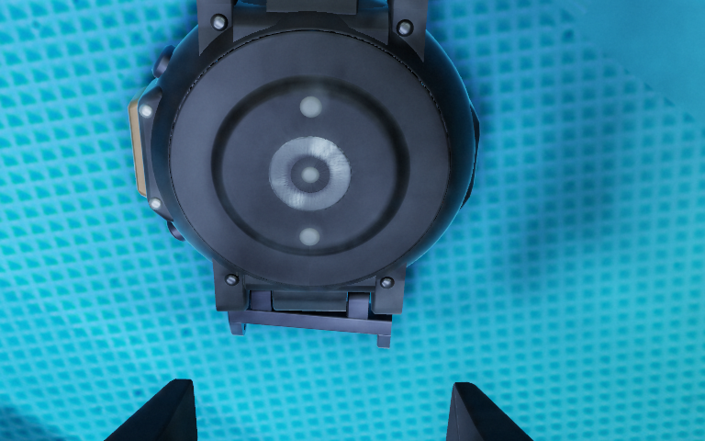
which farther the surface at column 401, row 230 vs the surface at column 32, row 313:
the surface at column 32, row 313
closer one (the surface at column 327, row 93, the surface at column 664, row 288):
the surface at column 327, row 93
d(the surface at column 641, row 283, the surface at column 186, row 366):
82 mm
camera range to the surface at column 610, row 342:
136 mm
depth of the surface at column 641, row 283:
130 mm
the surface at column 186, row 366 camera range:
137 mm
